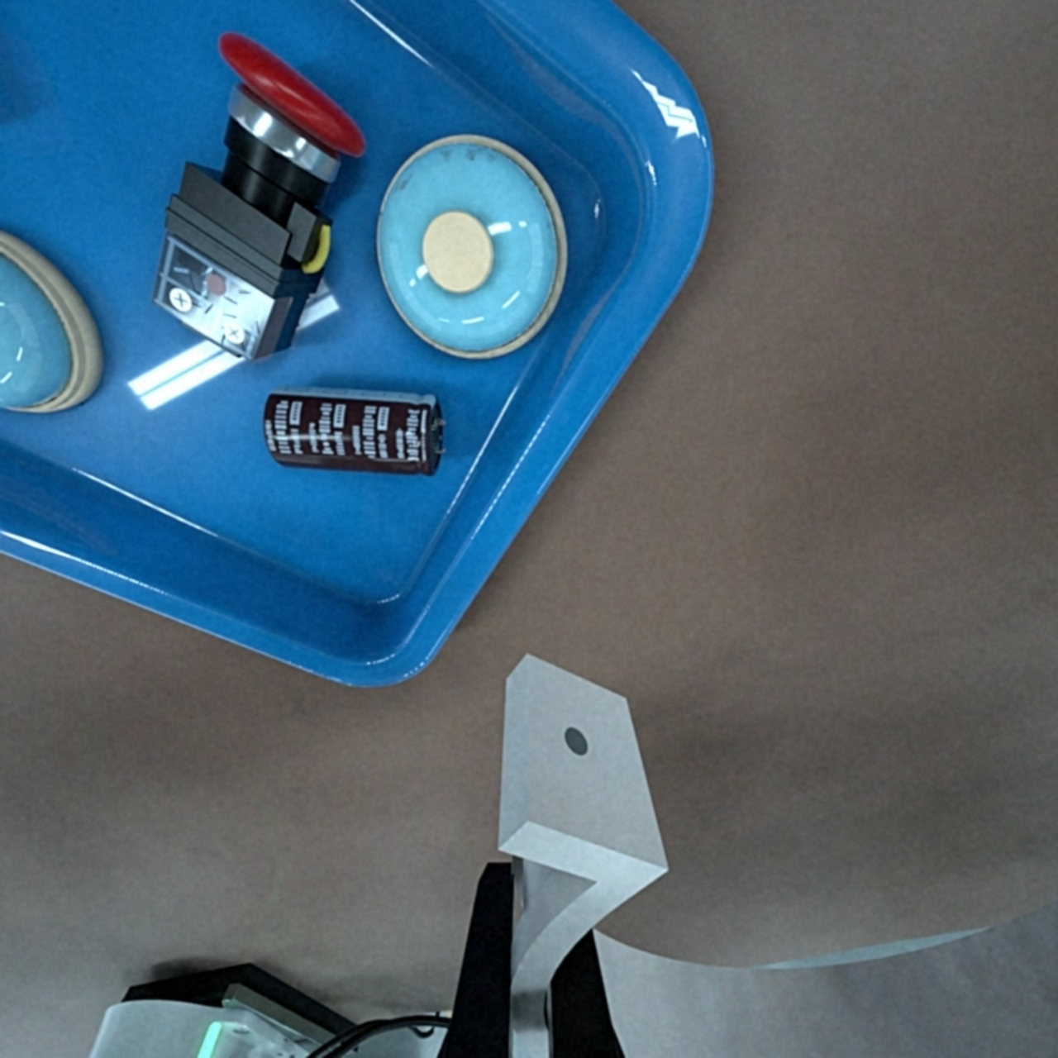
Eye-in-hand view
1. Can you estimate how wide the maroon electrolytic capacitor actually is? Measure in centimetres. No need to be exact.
About 3 cm.
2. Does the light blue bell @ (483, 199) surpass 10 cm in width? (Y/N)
N
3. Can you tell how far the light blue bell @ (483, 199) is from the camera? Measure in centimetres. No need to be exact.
Approximately 13 cm.
